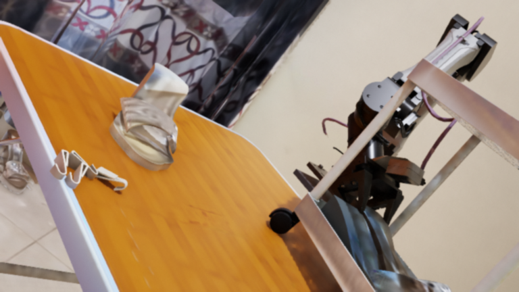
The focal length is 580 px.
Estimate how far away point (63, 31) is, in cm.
179.6
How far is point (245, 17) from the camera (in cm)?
174.7
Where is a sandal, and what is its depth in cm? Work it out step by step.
Location: (153, 98)
Edge pixels: (121, 104), (175, 124)
Size in pixels = √((175 - 121)² + (124 - 104)²) = 58 px
Physical size ≈ 8.1 cm
Distance from the camera = focal length × physical size / size in pixels = 580 × 8.1 / 58 = 81.0 cm
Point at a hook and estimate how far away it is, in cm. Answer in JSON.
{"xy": [63, 160], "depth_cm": 57.6}
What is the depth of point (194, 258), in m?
0.62
